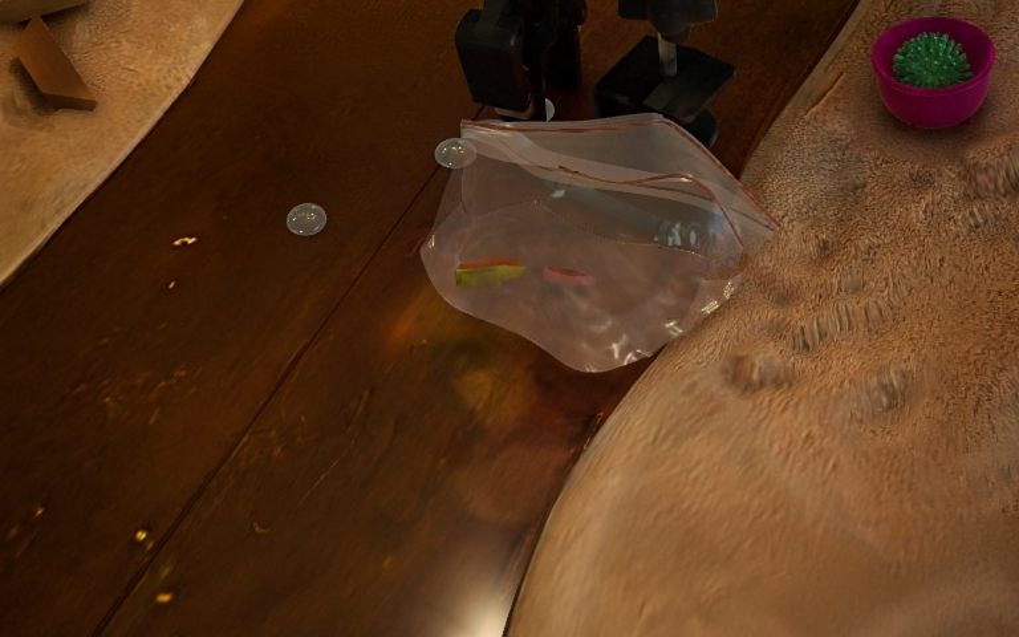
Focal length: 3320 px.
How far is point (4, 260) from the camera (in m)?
1.596
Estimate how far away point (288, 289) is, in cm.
157.5
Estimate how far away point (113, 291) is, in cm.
158.1
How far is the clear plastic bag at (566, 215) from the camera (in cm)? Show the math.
True span ≈ 14.6 cm
Opposite edges: (456, 159), (728, 298)
Span in pixels = √((728 - 456)² + (298 - 159)²) = 305 px
Distance = focal length · true span / span in pixels = 3320 · 14.6 / 305 = 158.9 cm
